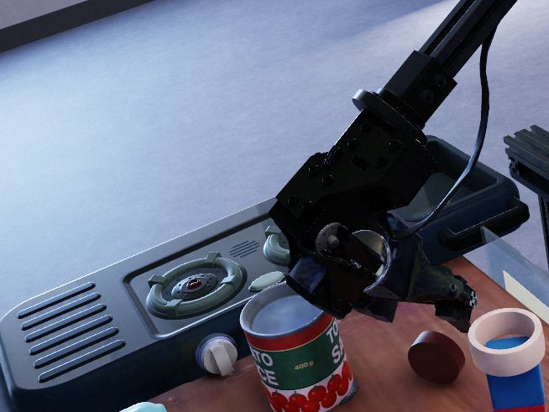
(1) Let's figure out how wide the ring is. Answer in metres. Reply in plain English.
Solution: About 0.041 meters.
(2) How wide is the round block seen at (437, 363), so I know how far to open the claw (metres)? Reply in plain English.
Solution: It's about 0.040 meters across.
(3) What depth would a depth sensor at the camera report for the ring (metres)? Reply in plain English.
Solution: Around 0.554 meters.
